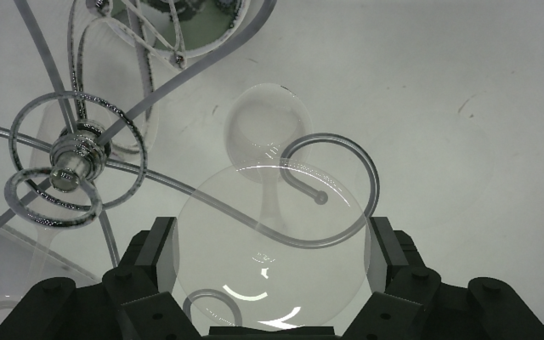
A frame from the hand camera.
Q: What's the left-right and up-down distance between where the gripper is pointing and the wine glass rack at <167, 22>? Use cm.
A: 9.7 cm left; 4.7 cm up
Q: How far ahead of the fingertips, in the direction they point, is the wine glass rack at <167, 22>? Use cm.
A: roughly 34.0 cm
